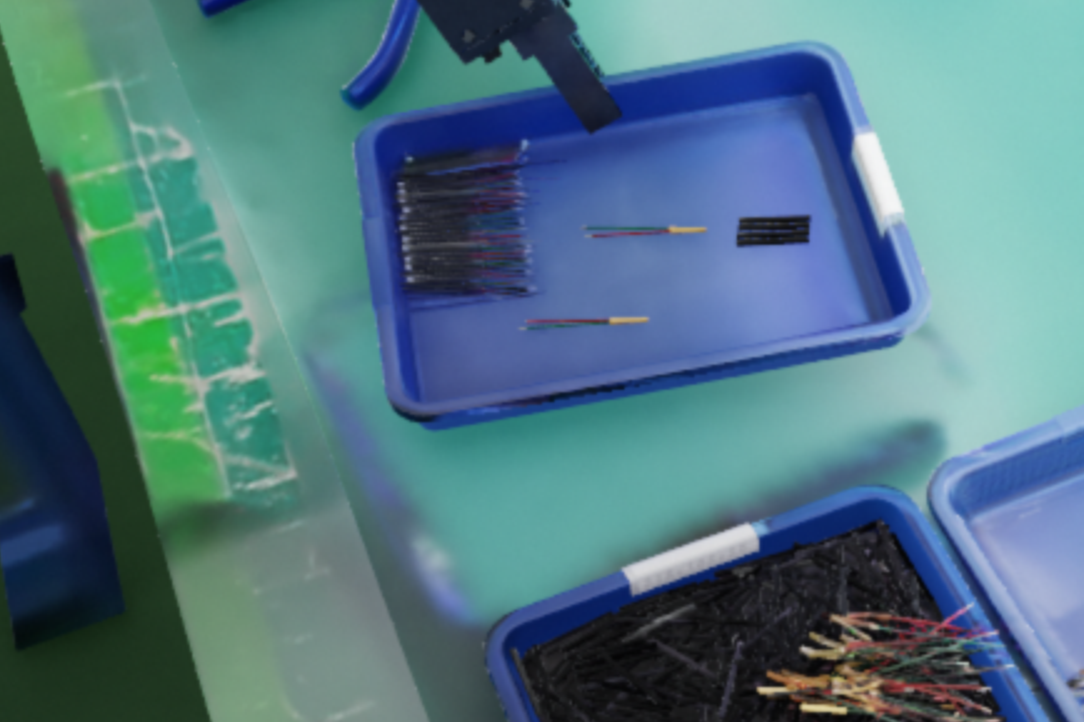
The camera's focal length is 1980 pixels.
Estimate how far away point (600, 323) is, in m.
0.81
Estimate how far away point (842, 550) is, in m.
0.71
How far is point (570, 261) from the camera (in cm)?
83.5
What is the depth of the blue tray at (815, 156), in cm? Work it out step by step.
Actual span ≈ 21.8 cm
Edges: (369, 281), (893, 185)
Span in pixels = √((893 − 369)² + (281 − 185)²) = 533 px
Distance from the camera = focal length × actual span ÷ span in pixels = 1980 × 21.8 ÷ 533 = 81.0 cm
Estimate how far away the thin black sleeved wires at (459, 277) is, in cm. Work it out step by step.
Actual span ≈ 5.9 cm
Edges: (399, 282), (539, 271)
Span in pixels = √((539 − 399)² + (282 − 271)²) = 140 px
Distance from the camera = focal length × actual span ÷ span in pixels = 1980 × 5.9 ÷ 140 = 83.4 cm
